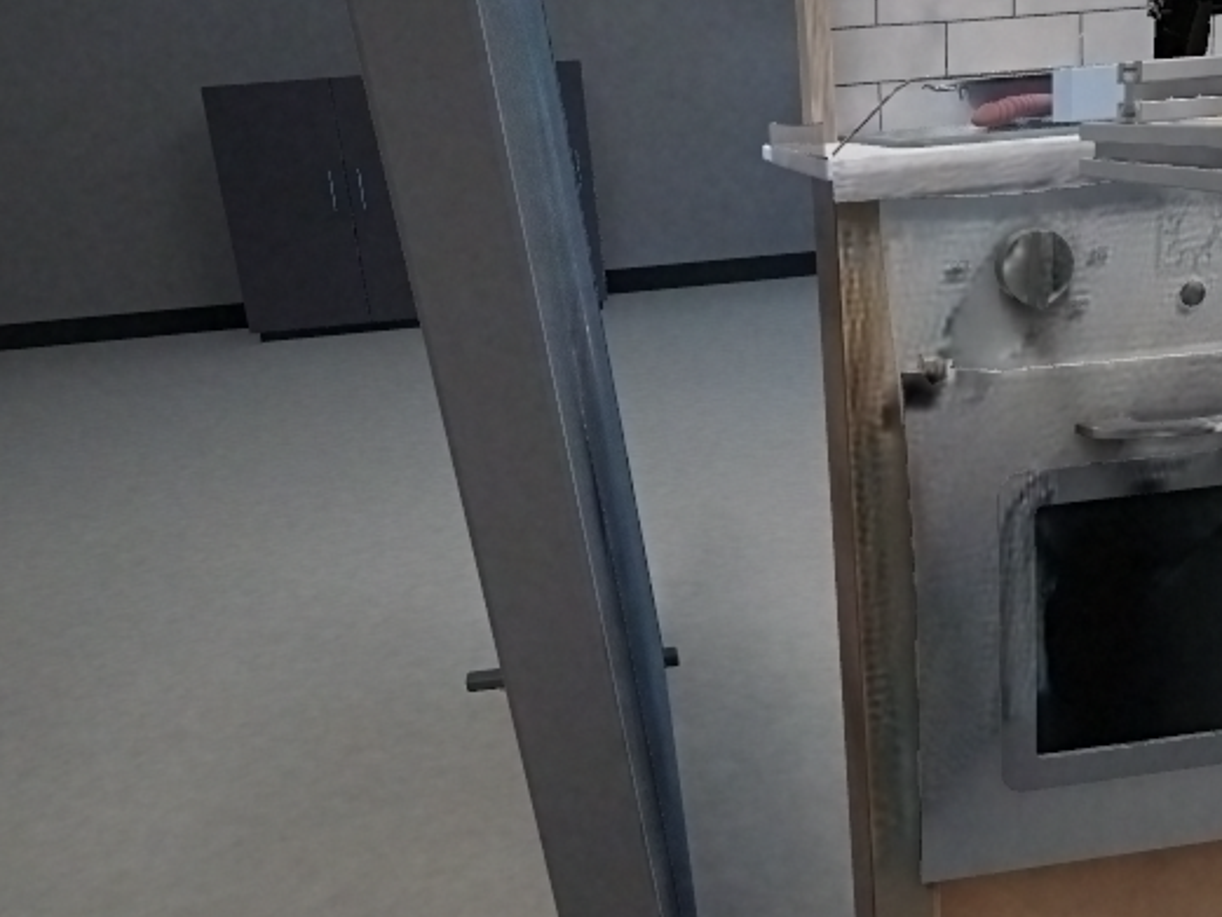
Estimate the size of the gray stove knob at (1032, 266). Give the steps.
Actual size ≈ 3.8 cm
Opposite edges: (1007, 292), (1062, 238)
Apparent size = √((1062 - 1007)² + (292 - 238)²) = 77 px
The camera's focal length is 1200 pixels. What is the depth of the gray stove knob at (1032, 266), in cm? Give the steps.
Distance from the camera = focal length · actual size / apparent size = 1200 · 3.8 / 77 = 59.2 cm
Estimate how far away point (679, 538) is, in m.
2.088
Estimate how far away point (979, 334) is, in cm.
63.3
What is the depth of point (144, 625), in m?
1.888
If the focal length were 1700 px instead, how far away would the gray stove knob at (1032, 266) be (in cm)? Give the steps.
Distance from the camera = focal length · actual size / apparent size = 1700 · 3.8 / 77 = 83.9 cm
